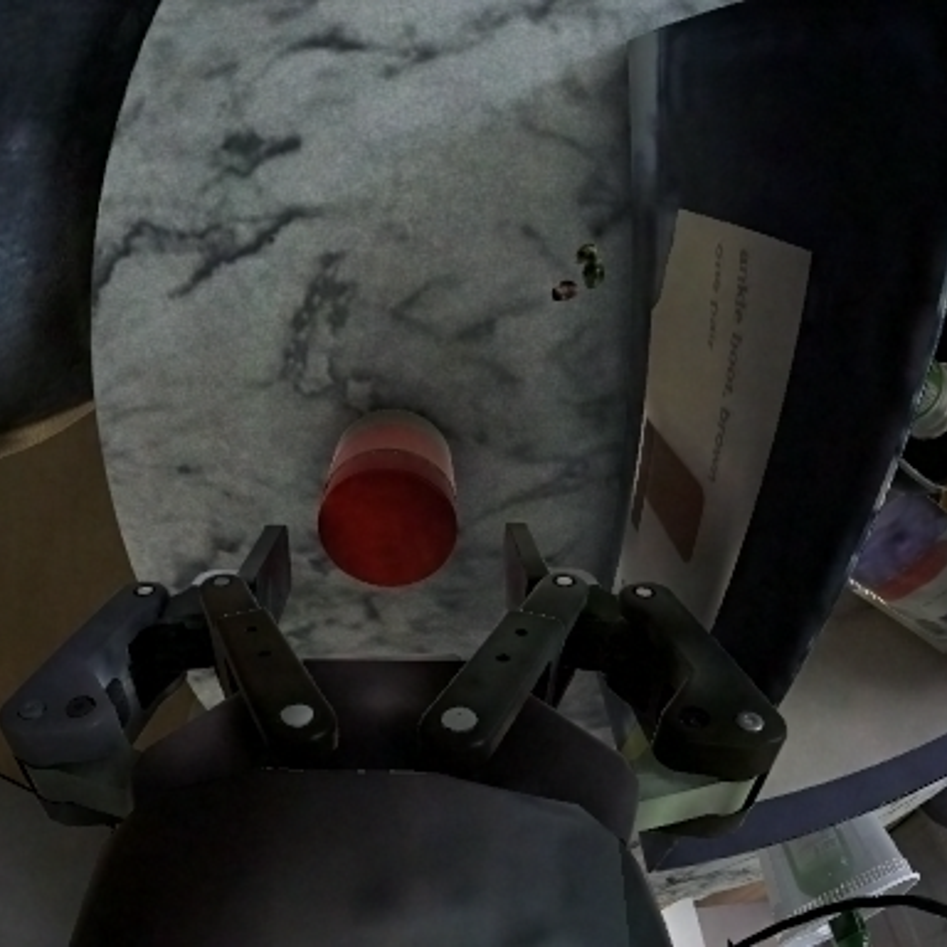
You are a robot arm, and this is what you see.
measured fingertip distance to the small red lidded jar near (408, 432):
0.037 m
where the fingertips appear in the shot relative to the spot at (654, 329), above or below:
below
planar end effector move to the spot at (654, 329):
0.083 m to the right, 0.070 m up
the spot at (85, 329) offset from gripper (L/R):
0.196 m to the left
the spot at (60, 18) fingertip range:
0.241 m
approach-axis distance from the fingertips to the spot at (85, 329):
0.146 m
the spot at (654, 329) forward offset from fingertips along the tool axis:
0.009 m
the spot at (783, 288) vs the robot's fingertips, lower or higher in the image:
higher
